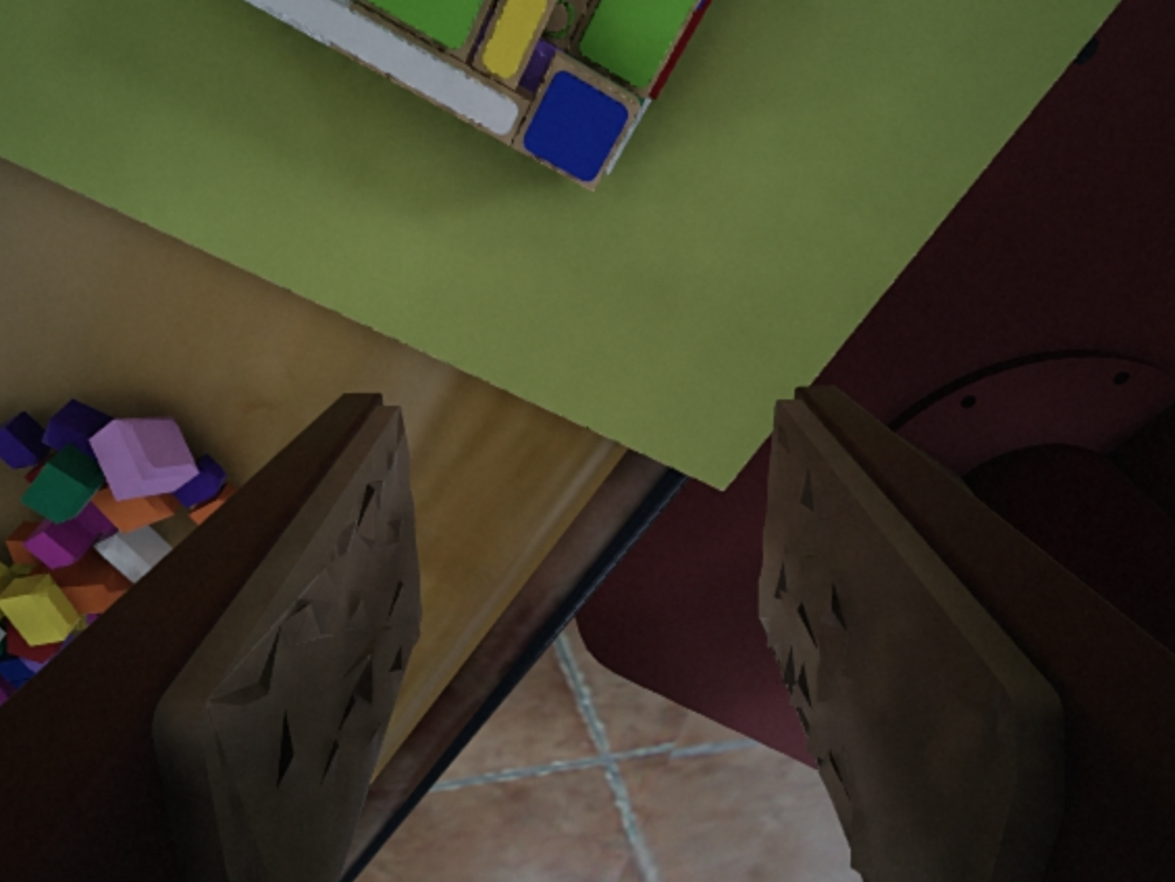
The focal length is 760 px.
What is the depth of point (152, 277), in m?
0.172
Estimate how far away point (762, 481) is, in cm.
50.2
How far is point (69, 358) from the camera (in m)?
0.183
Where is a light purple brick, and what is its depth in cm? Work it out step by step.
Position in the image: (148, 460)
Endpoints: (126, 418), (160, 492)
Span in pixels = √((160 − 126)² + (492 − 418)²) = 81 px
Actual span ≈ 2.0 cm
Distance from the camera = focal length × actual span / span in pixels = 760 × 2.0 / 81 = 18.8 cm
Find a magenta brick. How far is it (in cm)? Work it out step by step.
Position in the image: (63, 548)
Endpoints: (39, 524), (80, 557)
Span in pixels = √((80 − 39)² + (557 − 524)²) = 53 px
Actual span ≈ 1.3 cm
Distance from the camera = focal length × actual span / span in pixels = 760 × 1.3 / 53 = 18.6 cm
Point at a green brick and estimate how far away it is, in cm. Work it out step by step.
Position in the image: (67, 487)
Endpoints: (43, 515), (87, 455)
Span in pixels = √((87 − 43)² + (515 − 455)²) = 74 px
Actual span ≈ 1.8 cm
Distance from the camera = focal length × actual span / span in pixels = 760 × 1.8 / 74 = 18.5 cm
